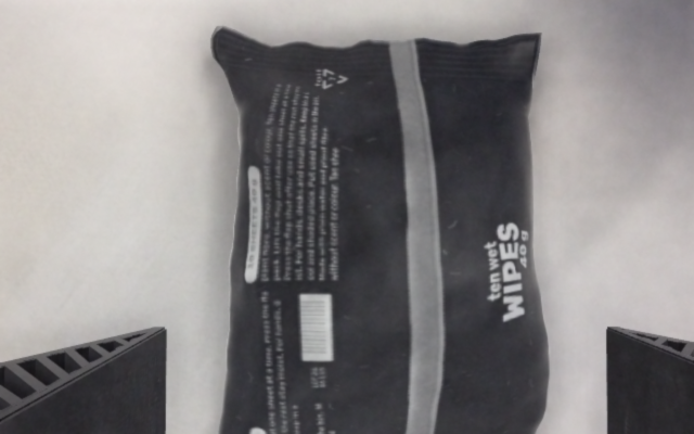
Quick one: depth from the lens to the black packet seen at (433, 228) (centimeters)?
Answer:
The depth is 8.0cm.
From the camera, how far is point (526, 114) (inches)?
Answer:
Somewhere near 3.9in.
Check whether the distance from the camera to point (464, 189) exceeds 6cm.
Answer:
yes
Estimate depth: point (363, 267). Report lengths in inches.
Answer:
The camera is 3.1in from point (363, 267).
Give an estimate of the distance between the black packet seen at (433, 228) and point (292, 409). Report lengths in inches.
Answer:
It comes to 2.0in.
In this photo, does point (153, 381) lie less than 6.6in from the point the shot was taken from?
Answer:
yes
